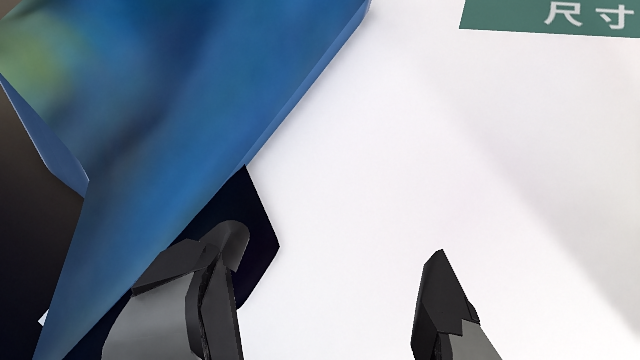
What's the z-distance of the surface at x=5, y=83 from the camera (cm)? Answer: 26.2cm
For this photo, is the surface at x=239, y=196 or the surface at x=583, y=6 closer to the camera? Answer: the surface at x=239, y=196
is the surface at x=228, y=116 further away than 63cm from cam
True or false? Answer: false
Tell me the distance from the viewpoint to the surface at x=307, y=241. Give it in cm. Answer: 30.8cm
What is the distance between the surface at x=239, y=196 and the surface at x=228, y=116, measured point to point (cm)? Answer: 5.5cm
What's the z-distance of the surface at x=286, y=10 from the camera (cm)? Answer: 31.9cm
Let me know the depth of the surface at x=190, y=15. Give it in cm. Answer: 29.6cm
